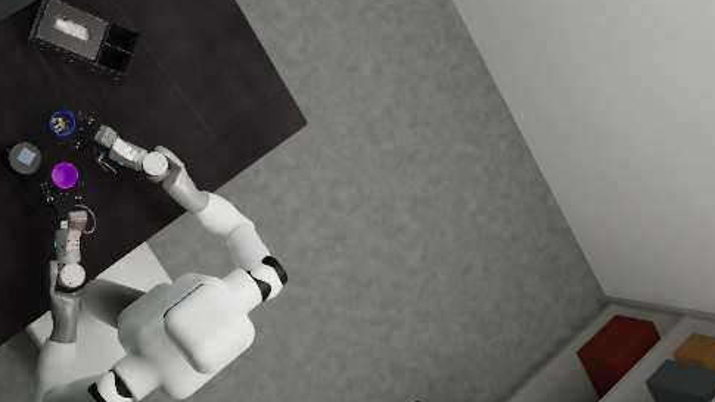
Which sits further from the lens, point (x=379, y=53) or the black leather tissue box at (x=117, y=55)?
Point (x=379, y=53).
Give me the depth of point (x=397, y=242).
371 centimeters.
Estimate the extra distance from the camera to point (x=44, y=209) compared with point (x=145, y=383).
36 centimeters.
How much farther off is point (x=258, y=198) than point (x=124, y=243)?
103 centimeters.
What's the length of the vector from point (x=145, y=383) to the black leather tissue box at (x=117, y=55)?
94 centimeters.
